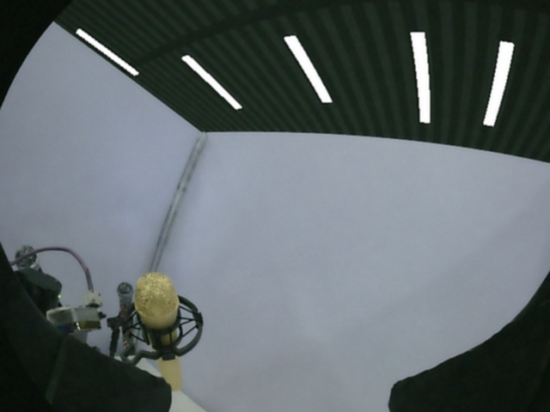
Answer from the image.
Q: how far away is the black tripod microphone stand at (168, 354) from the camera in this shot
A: That's 24.0 cm.
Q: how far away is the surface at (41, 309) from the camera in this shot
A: That's 22.7 cm.
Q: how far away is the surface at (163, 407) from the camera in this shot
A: That's 7.7 cm.
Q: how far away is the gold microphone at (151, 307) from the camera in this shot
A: That's 23.7 cm.
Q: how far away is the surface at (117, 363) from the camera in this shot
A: That's 5.6 cm.
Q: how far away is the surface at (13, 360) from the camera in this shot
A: That's 0.8 cm.
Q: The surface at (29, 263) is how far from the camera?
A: Maybe 32.8 cm.
